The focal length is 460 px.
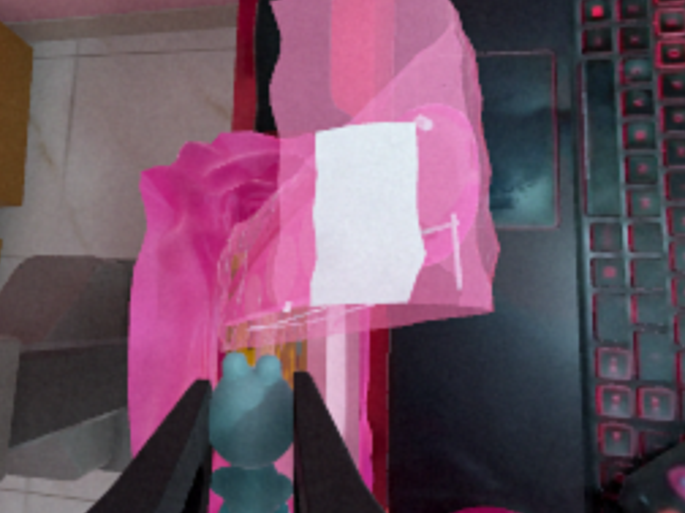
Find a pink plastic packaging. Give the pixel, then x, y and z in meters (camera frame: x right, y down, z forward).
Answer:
[406, 237], at (0.010, -0.003, 0.083)

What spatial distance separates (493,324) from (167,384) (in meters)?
0.17

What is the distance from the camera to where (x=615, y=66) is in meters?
0.28

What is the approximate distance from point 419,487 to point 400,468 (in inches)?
0.52

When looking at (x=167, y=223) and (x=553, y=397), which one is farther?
(x=553, y=397)

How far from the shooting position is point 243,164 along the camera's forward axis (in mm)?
210

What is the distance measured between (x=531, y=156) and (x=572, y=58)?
0.06 meters

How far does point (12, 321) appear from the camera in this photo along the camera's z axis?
0.87 m

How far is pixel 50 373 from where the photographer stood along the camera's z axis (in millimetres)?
583

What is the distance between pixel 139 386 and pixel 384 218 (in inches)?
5.03

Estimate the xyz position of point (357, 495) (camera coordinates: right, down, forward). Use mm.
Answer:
(1, 28, 56)

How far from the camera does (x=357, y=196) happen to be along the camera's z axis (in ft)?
0.28

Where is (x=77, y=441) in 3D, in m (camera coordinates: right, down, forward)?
(-0.561, 0.385, 0.900)

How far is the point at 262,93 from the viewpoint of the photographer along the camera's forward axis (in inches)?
10.60

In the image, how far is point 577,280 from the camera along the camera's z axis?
0.27 m

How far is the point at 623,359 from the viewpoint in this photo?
260 millimetres

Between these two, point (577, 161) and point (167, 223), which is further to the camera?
point (577, 161)
